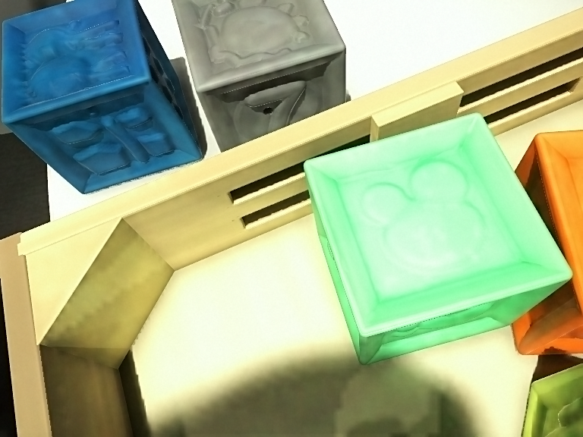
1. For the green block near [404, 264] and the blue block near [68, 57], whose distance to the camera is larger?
The blue block.
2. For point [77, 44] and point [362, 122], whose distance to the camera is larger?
Point [77, 44].
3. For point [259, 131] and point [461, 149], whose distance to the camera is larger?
Point [259, 131].
